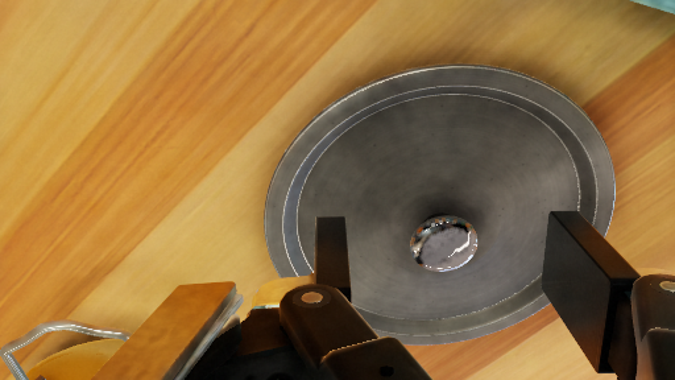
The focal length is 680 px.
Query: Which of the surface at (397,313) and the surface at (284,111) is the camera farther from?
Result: The surface at (397,313).
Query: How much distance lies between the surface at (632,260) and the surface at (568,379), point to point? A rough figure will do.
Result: Approximately 0.06 metres.
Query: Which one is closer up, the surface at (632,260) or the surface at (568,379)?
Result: The surface at (632,260).
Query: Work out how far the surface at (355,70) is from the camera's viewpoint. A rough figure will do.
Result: Approximately 0.17 metres.
